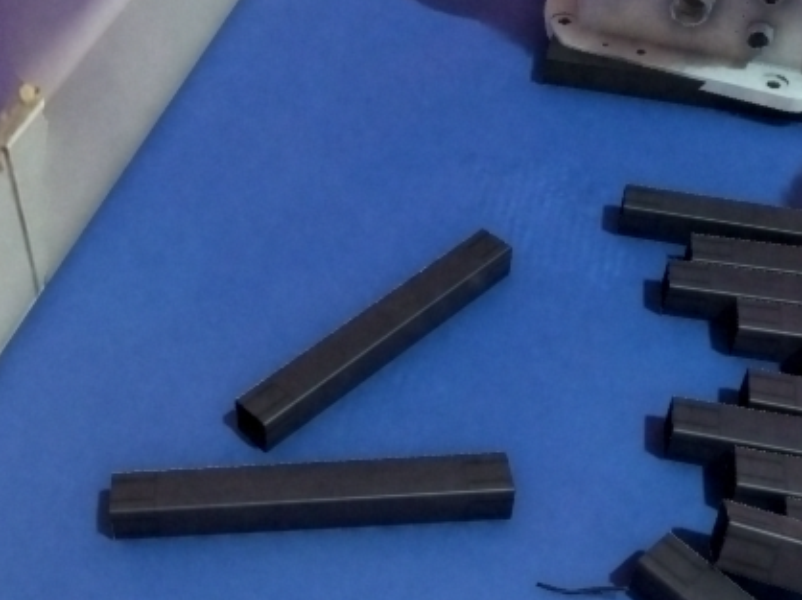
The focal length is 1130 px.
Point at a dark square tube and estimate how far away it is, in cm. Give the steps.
Pixel: (407, 501)
Edge pixels: (109, 506), (513, 485)
Apparent size = √((513 − 109)² + (506 − 485)²) = 405 px
True size ≈ 16.8 cm
Distance from the camera = focal length × true size ÷ apparent size = 1130 × 16.8 ÷ 405 = 46.9 cm
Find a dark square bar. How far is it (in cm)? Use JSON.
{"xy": [699, 443], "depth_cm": 48.4}
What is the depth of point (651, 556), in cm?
43.8
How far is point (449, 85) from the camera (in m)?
0.724
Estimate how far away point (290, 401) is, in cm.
50.6
